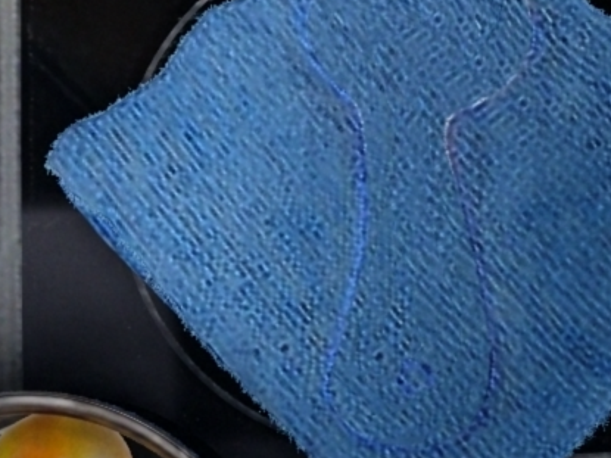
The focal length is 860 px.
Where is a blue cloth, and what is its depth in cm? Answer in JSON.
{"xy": [435, 192], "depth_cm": 17.0}
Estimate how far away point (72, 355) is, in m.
0.178
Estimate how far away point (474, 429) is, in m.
0.162
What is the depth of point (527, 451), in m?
0.160
